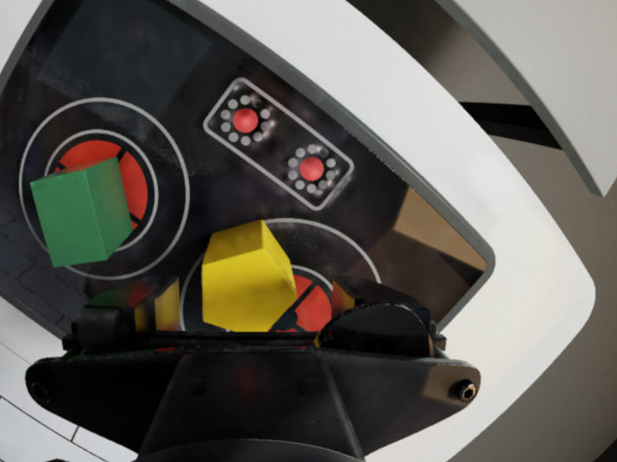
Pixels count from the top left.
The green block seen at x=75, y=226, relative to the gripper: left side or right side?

left

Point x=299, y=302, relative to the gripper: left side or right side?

right

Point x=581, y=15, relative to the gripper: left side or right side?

right

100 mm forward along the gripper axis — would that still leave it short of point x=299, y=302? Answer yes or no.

no

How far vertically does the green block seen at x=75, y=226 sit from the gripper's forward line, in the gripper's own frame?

up: 28 mm

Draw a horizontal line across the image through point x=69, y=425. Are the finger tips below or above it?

above

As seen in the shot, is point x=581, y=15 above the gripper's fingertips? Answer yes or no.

yes

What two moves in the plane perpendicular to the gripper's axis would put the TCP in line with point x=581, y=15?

right: 309 mm, up: 224 mm

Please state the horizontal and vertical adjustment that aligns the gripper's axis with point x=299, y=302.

right: 22 mm, down: 16 mm

